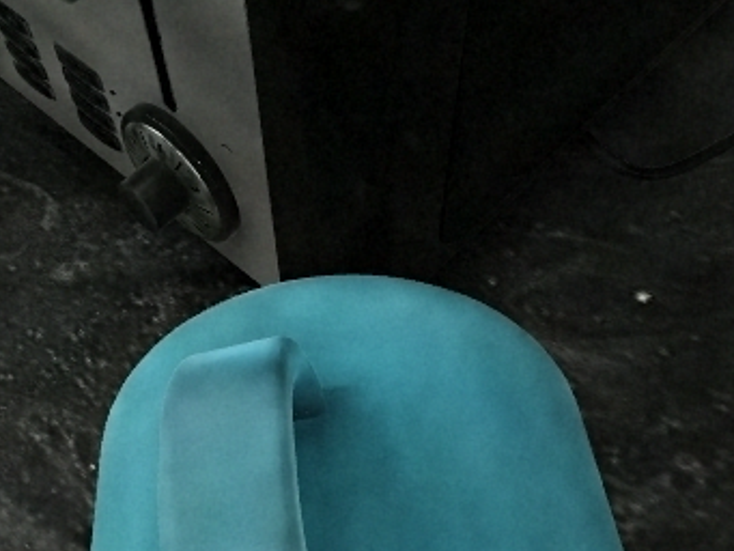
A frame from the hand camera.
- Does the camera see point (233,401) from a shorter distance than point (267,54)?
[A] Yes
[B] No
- [A]
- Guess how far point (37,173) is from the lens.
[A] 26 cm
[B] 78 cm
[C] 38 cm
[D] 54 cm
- [C]
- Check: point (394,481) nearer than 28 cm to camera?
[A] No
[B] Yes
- [B]
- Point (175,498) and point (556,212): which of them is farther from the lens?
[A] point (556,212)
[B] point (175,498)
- [A]
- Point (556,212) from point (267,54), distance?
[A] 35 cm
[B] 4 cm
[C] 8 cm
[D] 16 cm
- [D]
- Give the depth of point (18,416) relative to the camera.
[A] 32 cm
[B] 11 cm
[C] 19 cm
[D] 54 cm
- [A]
